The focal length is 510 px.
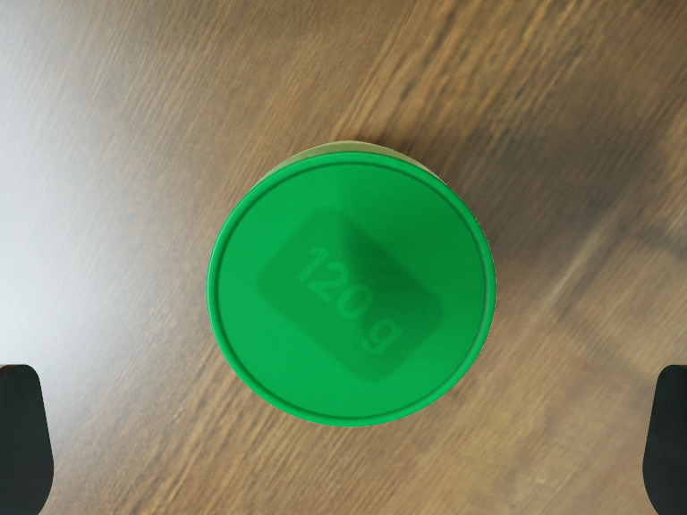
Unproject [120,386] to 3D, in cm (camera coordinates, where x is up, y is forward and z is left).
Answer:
(-5.4, 21.6, 9.4)

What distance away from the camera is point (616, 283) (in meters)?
0.204

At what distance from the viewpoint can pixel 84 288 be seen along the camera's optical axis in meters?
0.205

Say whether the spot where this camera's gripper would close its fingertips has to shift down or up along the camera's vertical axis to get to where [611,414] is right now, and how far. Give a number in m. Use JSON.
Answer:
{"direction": "down", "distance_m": 0.045}

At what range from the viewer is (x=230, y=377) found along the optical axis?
0.704 ft

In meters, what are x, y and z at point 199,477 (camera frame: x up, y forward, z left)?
(-0.097, 0.227, 0.064)

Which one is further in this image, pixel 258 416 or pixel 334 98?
pixel 258 416

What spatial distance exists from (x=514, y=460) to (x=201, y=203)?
171 millimetres

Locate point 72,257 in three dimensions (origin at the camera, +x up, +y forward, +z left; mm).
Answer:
(0, 201, 106)

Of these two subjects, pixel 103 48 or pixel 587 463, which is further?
pixel 587 463

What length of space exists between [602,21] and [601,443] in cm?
17.0

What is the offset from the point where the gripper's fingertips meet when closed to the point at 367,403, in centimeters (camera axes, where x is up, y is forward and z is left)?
(-1.4, 4.7, -0.5)

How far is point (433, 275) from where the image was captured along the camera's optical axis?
11.7cm

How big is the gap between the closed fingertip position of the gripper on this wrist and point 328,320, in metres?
0.042

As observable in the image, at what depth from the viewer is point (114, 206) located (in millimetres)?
196

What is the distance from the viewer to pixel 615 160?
0.192m

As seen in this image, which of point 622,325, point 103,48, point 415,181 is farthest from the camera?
point 622,325

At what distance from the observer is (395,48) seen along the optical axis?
7.16 inches

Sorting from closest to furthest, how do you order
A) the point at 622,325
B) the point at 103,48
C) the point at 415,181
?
the point at 415,181, the point at 103,48, the point at 622,325

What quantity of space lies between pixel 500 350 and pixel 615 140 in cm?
9.2

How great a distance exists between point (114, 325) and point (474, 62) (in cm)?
17.2

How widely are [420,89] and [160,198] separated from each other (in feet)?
0.344

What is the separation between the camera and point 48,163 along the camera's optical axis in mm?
192

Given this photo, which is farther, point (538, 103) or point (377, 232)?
point (538, 103)

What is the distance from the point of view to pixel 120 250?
0.201 meters

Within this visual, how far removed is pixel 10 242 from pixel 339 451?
0.158 meters

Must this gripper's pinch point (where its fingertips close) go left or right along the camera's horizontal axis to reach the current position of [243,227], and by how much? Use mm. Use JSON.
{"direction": "left", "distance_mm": 23}
